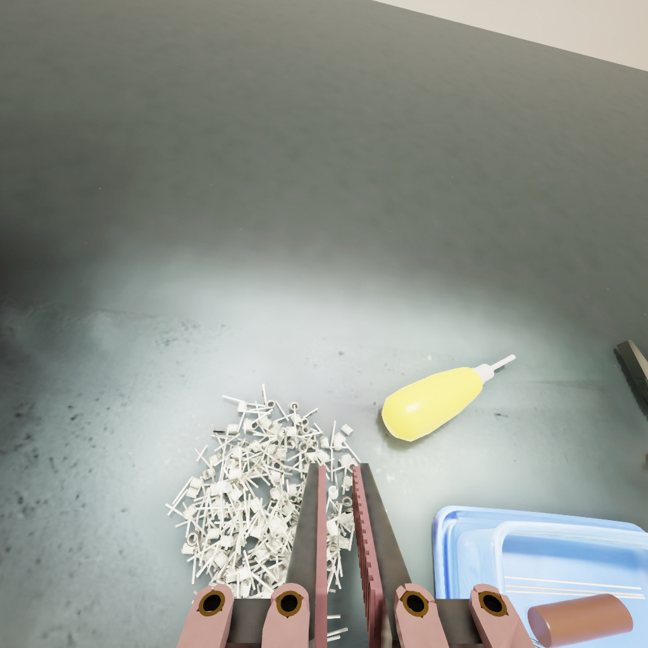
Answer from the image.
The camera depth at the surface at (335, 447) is 16.0 cm.
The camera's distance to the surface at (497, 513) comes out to 15.7 cm.
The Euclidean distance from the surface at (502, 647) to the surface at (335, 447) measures 9.8 cm.
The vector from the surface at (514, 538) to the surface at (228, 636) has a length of 14.1 cm.
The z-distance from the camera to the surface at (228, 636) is 7.3 cm.
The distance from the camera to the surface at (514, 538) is 15.2 cm.
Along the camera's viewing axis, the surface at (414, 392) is 15.9 cm out.
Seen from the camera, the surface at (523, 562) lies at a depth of 14.9 cm.
